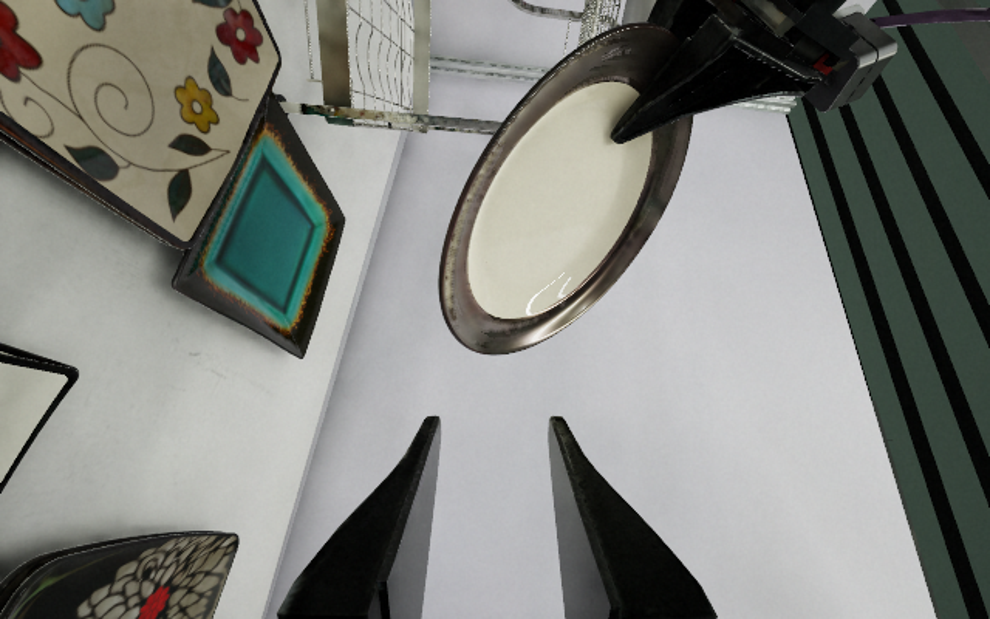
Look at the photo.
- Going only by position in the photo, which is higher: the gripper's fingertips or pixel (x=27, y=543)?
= the gripper's fingertips
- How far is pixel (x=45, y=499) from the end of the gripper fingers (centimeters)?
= 28.3
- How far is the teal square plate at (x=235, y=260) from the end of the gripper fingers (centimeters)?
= 31.8
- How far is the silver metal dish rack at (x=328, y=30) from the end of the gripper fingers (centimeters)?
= 42.2
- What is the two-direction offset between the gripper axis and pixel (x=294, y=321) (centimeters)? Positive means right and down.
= (-23.8, 4.2)
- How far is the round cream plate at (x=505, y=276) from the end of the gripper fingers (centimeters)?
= 14.1
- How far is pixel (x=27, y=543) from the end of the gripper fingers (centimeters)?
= 29.0
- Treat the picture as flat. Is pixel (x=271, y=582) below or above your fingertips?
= below
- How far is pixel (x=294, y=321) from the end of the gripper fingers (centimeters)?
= 37.1
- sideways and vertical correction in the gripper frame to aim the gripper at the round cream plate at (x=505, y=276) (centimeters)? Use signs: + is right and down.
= (0.7, -4.5)
